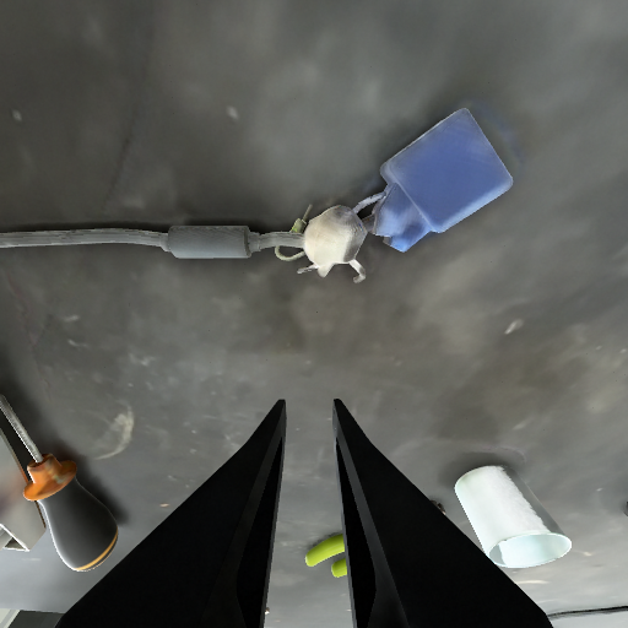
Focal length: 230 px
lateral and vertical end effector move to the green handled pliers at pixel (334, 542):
right 1 inch and down 8 inches
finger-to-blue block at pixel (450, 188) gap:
4 inches
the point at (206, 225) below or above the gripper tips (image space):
above
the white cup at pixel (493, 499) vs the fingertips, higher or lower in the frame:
lower
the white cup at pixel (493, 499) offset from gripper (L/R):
right 5 inches
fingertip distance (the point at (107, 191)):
5 inches
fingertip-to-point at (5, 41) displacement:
left 4 inches, up 5 inches and forward 1 inch
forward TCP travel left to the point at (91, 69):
1 inch
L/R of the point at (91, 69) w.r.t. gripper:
left
